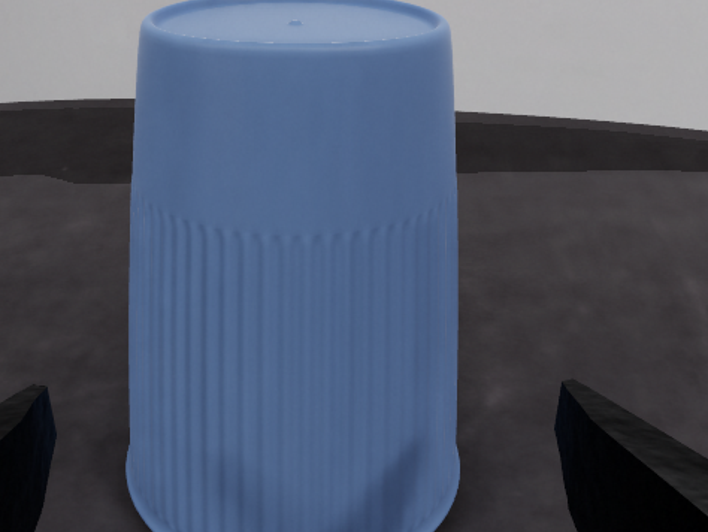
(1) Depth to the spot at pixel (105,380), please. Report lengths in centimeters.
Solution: 22.2 cm
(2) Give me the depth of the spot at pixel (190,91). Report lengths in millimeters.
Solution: 124 mm
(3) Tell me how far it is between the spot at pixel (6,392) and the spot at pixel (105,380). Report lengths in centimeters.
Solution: 3.0 cm
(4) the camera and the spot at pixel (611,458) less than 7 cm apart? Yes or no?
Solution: no
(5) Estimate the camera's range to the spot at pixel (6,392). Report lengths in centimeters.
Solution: 21.3 cm
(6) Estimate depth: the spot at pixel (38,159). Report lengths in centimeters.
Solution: 38.2 cm
